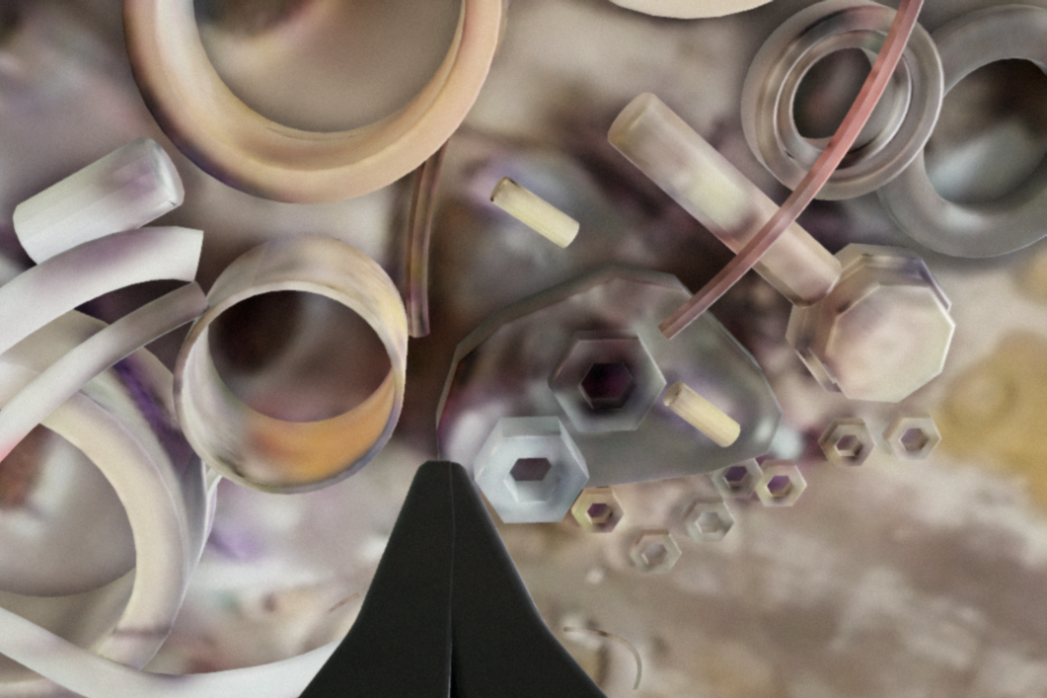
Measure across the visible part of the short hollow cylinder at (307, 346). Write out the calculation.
Physical span ≈ 3.5 cm
Endpoints: (239, 484), (357, 249)
Span in the image = √((357 - 239)² + (484 - 249)²) = 263 px
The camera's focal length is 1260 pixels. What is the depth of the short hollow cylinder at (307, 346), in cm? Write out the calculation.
Distance = focal length · physical span / span in the image = 1260 · 3.5 / 263 = 16.8 cm
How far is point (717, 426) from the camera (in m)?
0.171
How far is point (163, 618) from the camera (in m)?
0.169
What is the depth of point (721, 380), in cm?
17.3
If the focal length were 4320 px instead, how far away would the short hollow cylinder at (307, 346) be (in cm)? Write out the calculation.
Distance = focal length · physical span / span in the image = 4320 · 3.5 / 263 = 57.5 cm
